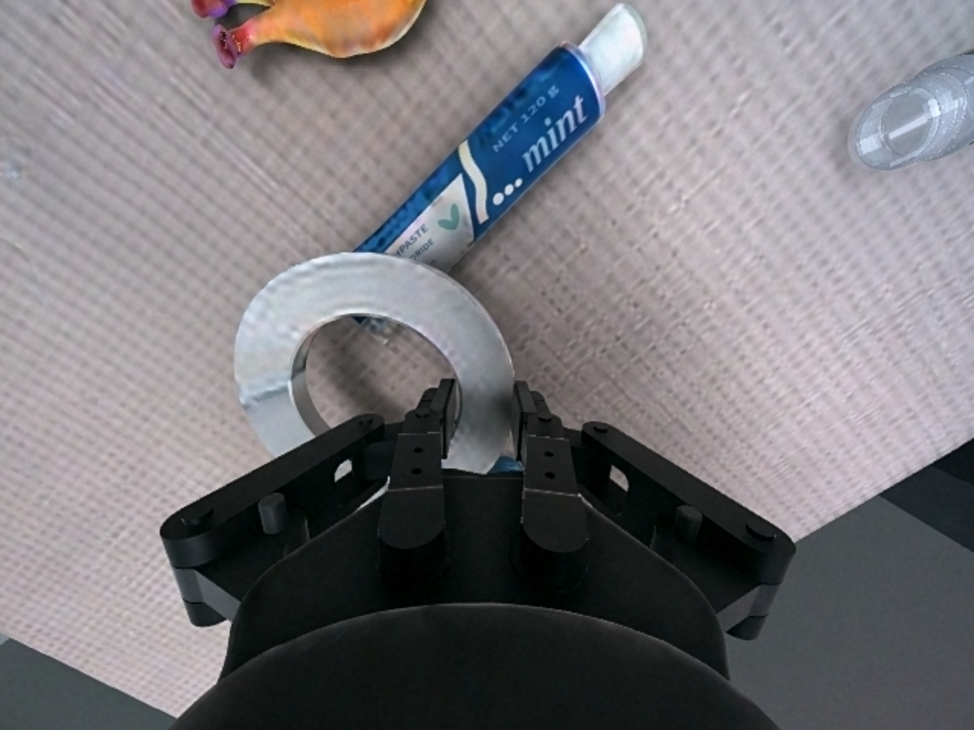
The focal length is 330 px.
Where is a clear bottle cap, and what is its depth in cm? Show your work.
Pixel: (889, 116)
Edges: (888, 86), (925, 159)
Size in the image = √((925 − 888)² + (159 − 86)²) = 82 px
Real size ≈ 3.6 cm
Distance from the camera = focal length × real size ÷ size in the image = 330 × 3.6 ÷ 82 = 14.5 cm
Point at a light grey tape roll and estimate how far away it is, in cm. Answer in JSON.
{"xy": [291, 329], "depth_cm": 14.2}
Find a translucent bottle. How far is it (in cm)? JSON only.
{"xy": [965, 134], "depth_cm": 13.9}
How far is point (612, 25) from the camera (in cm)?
13.8
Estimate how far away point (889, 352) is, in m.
0.214
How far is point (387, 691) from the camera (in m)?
0.023
